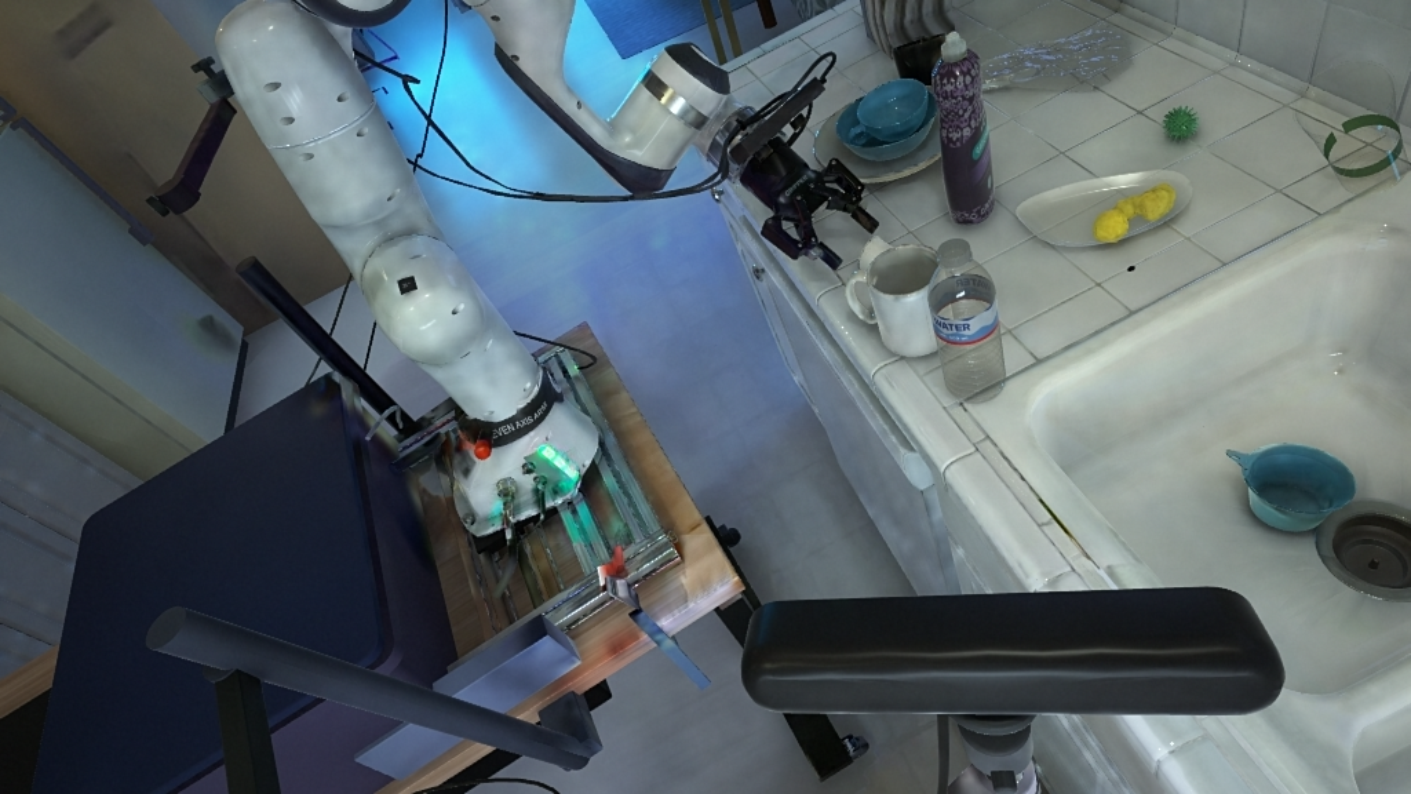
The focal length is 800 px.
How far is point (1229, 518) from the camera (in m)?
0.886
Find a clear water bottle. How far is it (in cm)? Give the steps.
Position in the image: (969, 368)
Edges: (934, 334), (1000, 324)
Apparent size = sqrt((1000 - 934)^2 + (334 - 324)^2) = 67 px
Actual size: about 6.2 cm
Distance = focal length * actual size / apparent size = 800 * 6.2 / 67 = 74.0 cm
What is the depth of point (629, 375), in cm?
244.7
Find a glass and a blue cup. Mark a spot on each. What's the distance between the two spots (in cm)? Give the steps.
Glass: pixel (1356, 146), depth: about 82.2 cm
Blue cup: pixel (1322, 480), depth: about 84.9 cm
Offset across the image: about 34.5 cm
Depth offset = 84.9 - 82.2 = 2.7 cm
Distance = sqrt(offset across the image^2 + depth offset^2) = sqrt(34.5^2 + 2.7^2) = 34.6 cm
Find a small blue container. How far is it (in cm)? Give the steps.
Position in the image: (897, 99)
Edges: (857, 115), (927, 106)
Apparent size = sqrt((927 - 857)^2 + (115 - 106)^2) = 71 px
Actual size: about 10.3 cm
Distance = focal length * actual size / apparent size = 800 * 10.3 / 71 = 116.1 cm
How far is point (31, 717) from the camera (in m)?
1.160
